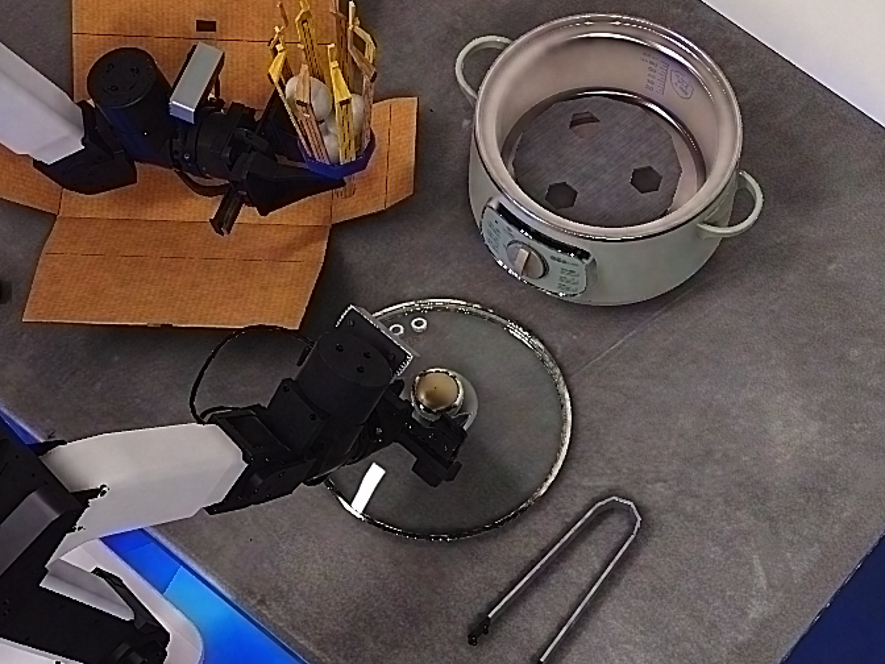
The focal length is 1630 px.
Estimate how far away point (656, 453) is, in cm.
147.1
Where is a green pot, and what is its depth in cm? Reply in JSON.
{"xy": [692, 77], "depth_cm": 147.5}
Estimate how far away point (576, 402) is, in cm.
148.4
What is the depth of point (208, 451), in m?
1.121
